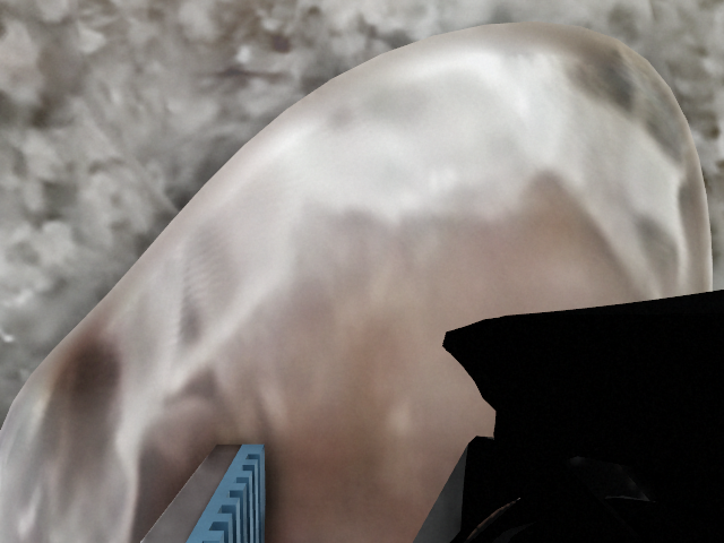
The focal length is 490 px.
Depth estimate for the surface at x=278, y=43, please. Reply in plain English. Along the camera's viewing axis, the surface at x=278, y=43 is 0.134 meters out.
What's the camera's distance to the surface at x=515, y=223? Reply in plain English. The camera's distance to the surface at x=515, y=223 comes out to 0.097 meters.
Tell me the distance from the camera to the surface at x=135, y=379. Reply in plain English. The surface at x=135, y=379 has a depth from the camera of 0.094 meters.
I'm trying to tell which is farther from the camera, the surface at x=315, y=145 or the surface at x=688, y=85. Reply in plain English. Ranking the surface at x=315, y=145 and the surface at x=688, y=85 by depth, the farther comes out as the surface at x=688, y=85.
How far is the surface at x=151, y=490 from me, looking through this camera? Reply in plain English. Judging by eye, the surface at x=151, y=490 is 0.090 meters from the camera.
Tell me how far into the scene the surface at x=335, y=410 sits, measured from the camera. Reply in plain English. Along the camera's viewing axis, the surface at x=335, y=410 is 0.091 meters out.
